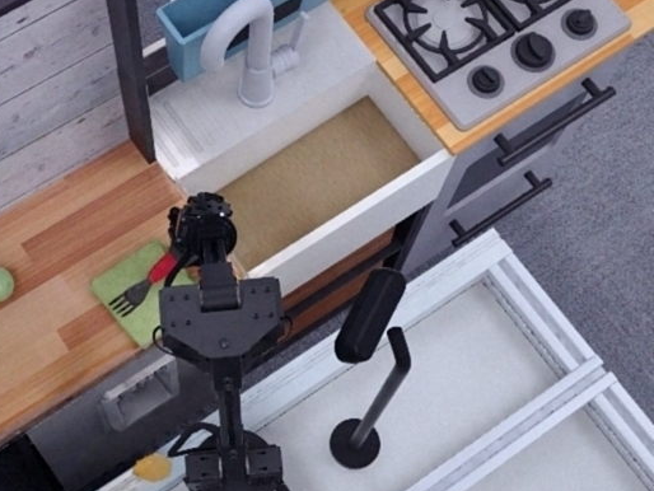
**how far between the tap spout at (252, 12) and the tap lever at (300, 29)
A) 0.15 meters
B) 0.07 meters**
A) 0.15 meters

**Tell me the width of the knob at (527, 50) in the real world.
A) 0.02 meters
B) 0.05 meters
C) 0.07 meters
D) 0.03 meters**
B) 0.05 meters

